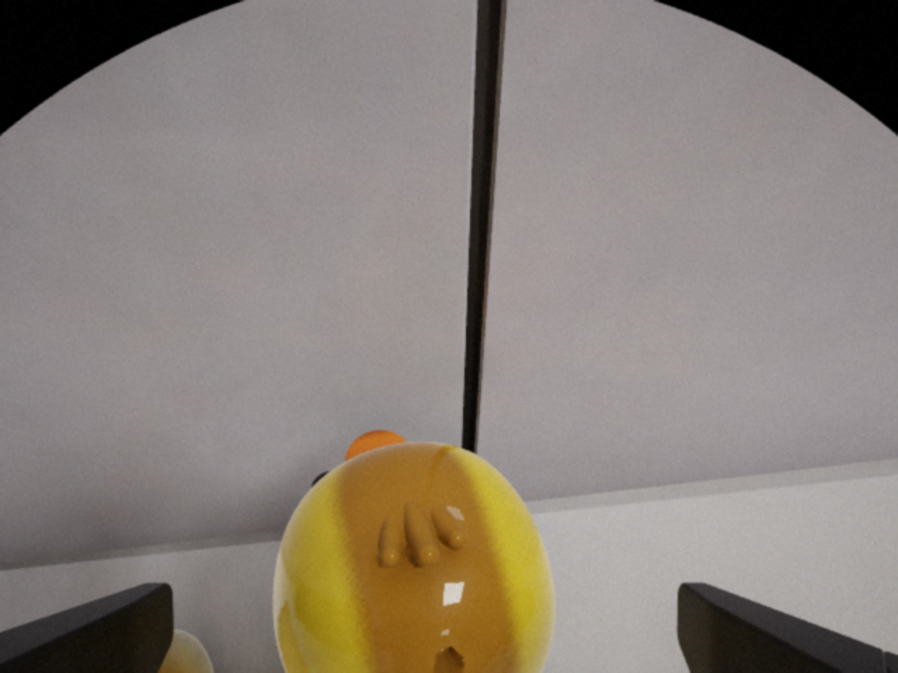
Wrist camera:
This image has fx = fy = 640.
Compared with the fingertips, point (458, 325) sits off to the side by 0.6 cm right.
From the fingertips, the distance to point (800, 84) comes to 12.5 cm.
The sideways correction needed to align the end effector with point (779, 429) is 11.8 cm right.
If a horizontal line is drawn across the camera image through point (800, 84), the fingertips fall below it.
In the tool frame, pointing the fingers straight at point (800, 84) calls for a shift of 7.5 cm right and 9.7 cm up.
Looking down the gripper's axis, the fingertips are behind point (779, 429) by 11.3 cm.
